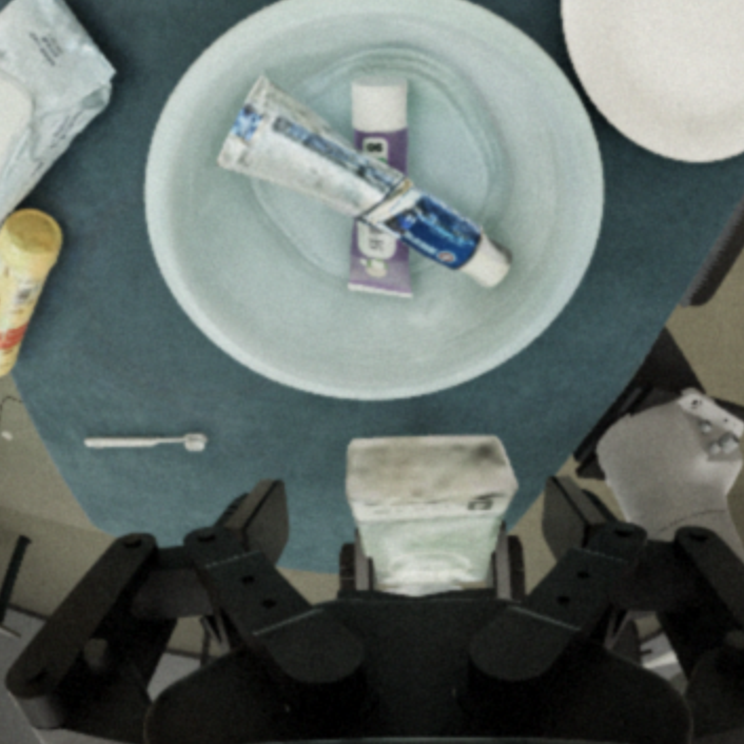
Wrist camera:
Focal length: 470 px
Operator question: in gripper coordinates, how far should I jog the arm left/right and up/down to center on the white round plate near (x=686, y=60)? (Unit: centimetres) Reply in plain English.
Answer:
It's 19.2 cm right and 24.9 cm up.
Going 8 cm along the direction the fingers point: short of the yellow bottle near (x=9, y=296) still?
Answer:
Yes
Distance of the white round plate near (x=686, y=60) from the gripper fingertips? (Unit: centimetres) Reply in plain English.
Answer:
The gap is 34.2 cm.
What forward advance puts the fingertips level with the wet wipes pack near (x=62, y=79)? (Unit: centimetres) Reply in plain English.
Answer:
About 8.3 cm along the axis.
